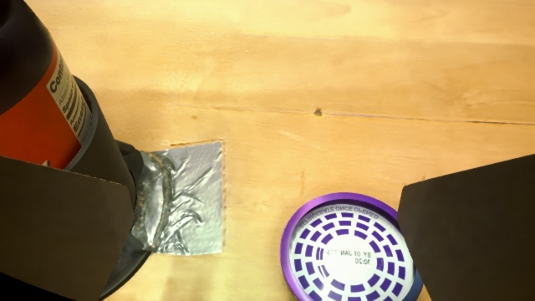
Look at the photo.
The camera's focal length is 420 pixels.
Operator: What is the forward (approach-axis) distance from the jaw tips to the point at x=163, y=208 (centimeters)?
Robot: About 7.7 cm along the axis.
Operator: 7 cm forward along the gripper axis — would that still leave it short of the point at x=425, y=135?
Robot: yep
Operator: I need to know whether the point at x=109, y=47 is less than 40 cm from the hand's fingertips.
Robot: yep
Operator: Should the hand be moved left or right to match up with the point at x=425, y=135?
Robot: Confirmed: right.
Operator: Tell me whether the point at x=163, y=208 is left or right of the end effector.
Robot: I'm going with left.
